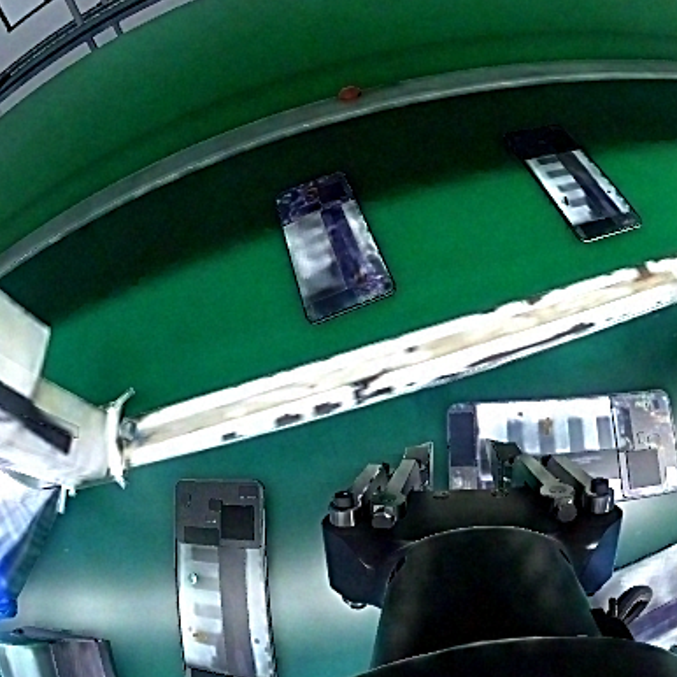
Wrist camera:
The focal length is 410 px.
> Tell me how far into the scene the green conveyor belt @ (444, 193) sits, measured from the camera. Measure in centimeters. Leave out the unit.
35.7
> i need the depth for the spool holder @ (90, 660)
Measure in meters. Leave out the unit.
0.236
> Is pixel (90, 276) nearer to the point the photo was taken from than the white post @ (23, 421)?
No
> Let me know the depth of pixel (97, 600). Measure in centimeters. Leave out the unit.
26.2
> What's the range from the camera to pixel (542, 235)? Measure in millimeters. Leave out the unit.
313
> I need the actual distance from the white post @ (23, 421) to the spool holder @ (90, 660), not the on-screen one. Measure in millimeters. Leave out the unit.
211
